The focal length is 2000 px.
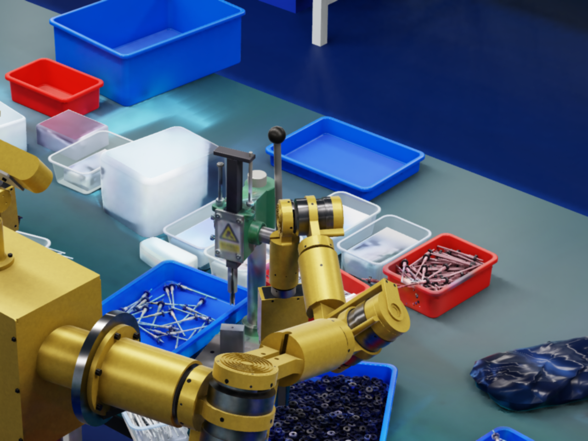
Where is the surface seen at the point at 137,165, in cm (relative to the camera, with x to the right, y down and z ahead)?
(-33.1, -11.6, 421.2)

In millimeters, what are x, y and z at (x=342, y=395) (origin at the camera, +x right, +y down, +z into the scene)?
(90, 323, 3692)

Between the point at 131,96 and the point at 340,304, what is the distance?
5.449 ft

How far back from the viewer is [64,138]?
14.808ft

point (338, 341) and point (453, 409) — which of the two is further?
point (453, 409)

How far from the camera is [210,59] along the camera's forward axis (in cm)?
489.4

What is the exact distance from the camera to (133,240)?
4.210 meters

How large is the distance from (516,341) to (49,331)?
123.0cm

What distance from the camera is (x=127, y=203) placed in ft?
13.875

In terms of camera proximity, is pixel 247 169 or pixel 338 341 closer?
pixel 338 341

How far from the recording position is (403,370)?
3.800 meters

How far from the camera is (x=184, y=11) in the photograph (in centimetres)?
507.9

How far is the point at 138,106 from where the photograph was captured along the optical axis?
4760 millimetres

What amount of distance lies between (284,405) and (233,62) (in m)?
1.607

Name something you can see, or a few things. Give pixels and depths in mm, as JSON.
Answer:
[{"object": "press lever", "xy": [276, 136], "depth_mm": 3493}, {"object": "blue tray", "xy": [372, 170], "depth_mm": 4493}, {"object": "dark plastic bag", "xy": [511, 370], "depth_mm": 3702}]

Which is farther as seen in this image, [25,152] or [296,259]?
[296,259]

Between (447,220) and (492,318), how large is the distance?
0.395m

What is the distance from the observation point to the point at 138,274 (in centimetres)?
409.3
